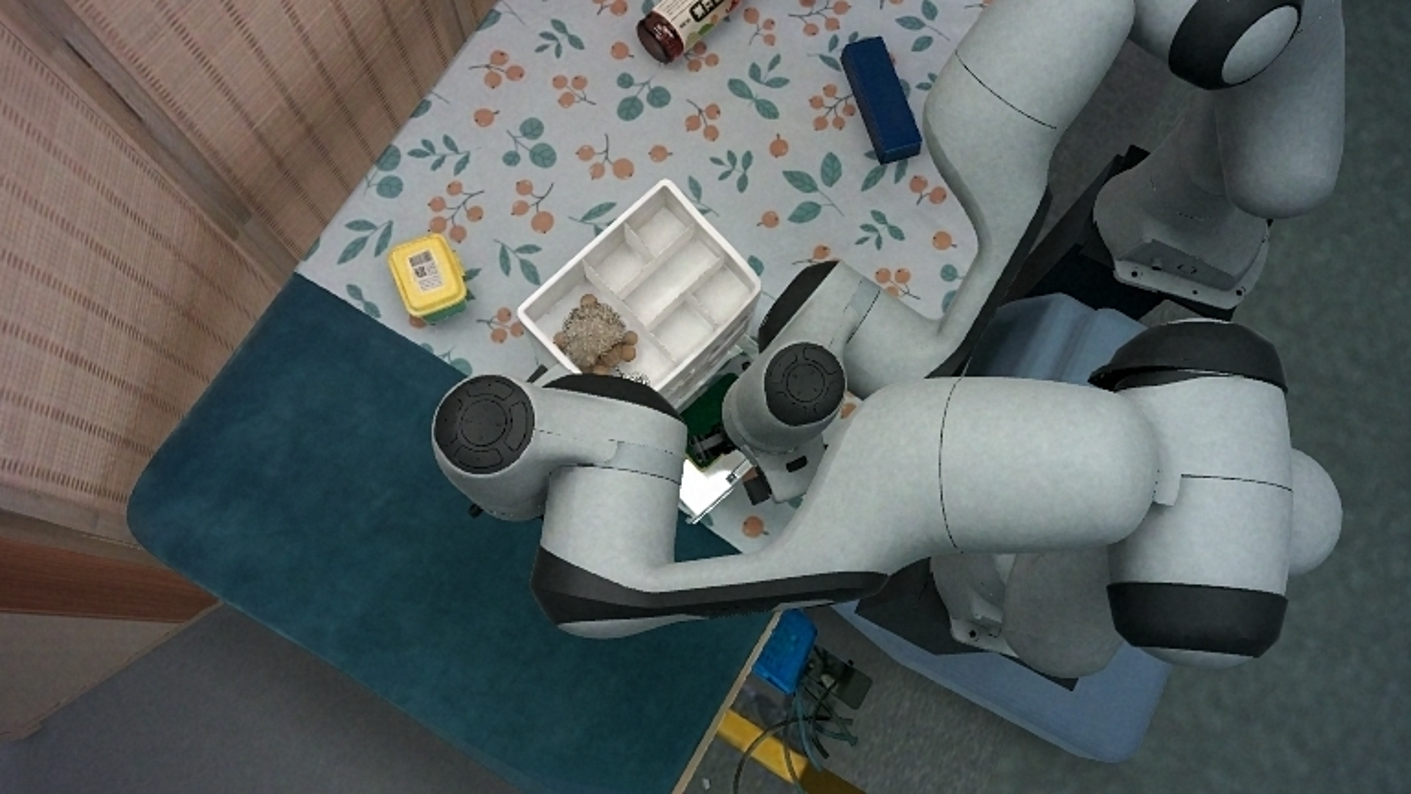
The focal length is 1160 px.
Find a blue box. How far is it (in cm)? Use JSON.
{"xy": [868, 63], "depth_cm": 149.0}
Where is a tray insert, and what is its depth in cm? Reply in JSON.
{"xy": [667, 254], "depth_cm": 124.1}
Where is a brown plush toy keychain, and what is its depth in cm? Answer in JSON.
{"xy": [581, 344], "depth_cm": 118.9}
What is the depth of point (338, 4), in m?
1.616
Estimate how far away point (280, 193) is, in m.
1.796
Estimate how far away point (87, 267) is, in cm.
133.3
